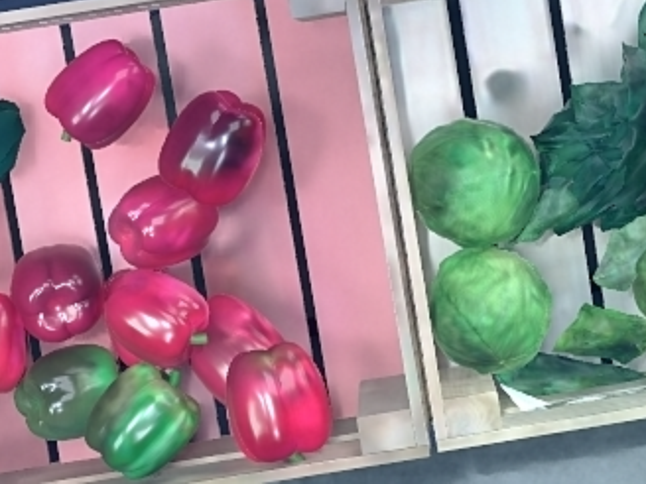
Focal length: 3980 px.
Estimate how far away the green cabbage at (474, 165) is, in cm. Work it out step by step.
Actual span ≈ 9.3 cm
Endpoints: (474, 120), (474, 247)
Span in pixels = 247 - 120 = 127 px
Distance = focal length · actual span / span in pixels = 3980 · 9.3 / 127 = 291.4 cm
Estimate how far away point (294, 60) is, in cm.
294.7
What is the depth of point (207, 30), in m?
2.940
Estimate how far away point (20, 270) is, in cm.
291.1
